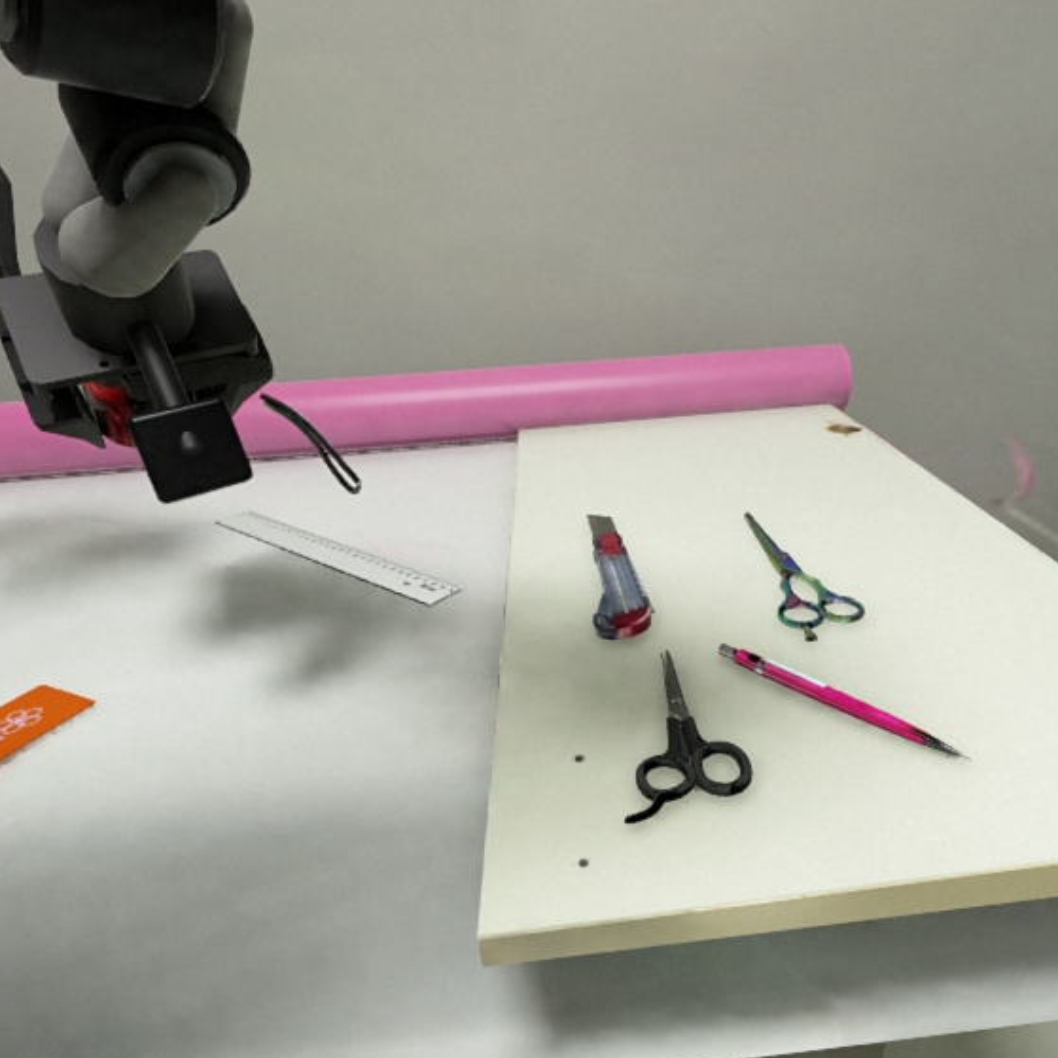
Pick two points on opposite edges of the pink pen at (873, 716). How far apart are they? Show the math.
True size ≈ 14.4 cm
Endpoints: (719, 647), (970, 759)
Size in the image = √((970 - 719)² + (759 - 647)²) = 275 px
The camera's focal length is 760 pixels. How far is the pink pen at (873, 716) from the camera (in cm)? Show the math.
Depth = focal length × true size / size in the image = 760 × 14.4 / 275 = 39.8 cm
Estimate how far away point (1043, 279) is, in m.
1.231
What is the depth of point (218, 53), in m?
0.270
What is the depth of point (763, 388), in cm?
92.2
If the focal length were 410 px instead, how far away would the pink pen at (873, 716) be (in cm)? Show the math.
Depth = focal length × true size / size in the image = 410 × 14.4 / 275 = 21.5 cm
